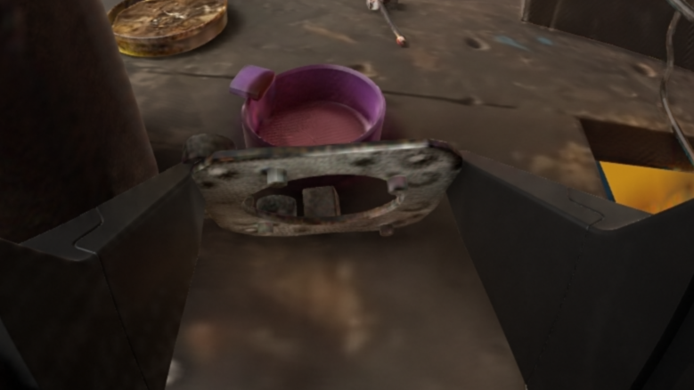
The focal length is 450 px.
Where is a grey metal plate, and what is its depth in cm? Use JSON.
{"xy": [244, 175], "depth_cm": 9.3}
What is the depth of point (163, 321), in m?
0.07
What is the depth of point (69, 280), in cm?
4.6
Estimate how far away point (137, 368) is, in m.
0.06
